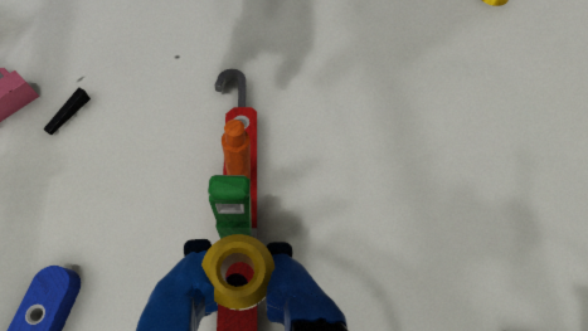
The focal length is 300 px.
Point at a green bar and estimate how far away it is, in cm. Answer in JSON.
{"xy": [224, 208], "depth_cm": 13.1}
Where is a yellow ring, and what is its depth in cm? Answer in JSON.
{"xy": [241, 248], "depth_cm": 10.6}
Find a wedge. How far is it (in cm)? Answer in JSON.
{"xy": [63, 116], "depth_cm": 24.1}
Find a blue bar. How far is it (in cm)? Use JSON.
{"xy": [35, 322], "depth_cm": 18.0}
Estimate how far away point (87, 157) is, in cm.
23.5
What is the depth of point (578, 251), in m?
0.208
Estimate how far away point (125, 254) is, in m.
0.209
